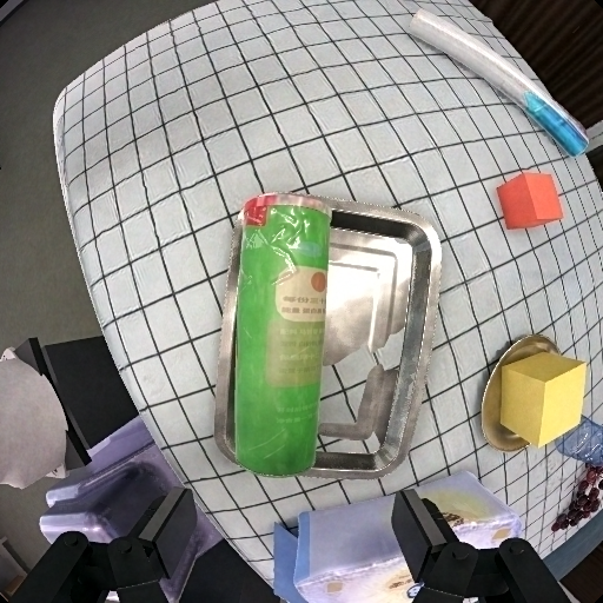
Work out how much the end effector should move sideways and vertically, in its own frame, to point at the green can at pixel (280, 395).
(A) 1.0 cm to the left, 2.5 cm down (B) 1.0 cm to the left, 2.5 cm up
(B)

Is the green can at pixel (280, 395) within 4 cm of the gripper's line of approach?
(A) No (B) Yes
(B)

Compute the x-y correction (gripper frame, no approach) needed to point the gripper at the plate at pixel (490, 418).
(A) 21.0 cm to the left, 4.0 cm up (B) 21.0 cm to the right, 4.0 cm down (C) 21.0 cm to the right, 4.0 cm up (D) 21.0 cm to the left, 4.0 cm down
(B)

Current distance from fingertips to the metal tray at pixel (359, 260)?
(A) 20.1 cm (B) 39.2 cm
(A)

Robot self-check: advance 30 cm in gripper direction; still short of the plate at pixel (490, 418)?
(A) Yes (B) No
(B)

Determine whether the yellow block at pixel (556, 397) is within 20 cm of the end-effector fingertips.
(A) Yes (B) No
(B)

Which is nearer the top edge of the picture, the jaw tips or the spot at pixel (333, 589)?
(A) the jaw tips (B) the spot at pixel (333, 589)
(A)

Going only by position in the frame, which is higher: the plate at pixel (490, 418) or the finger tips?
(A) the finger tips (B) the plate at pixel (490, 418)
(B)

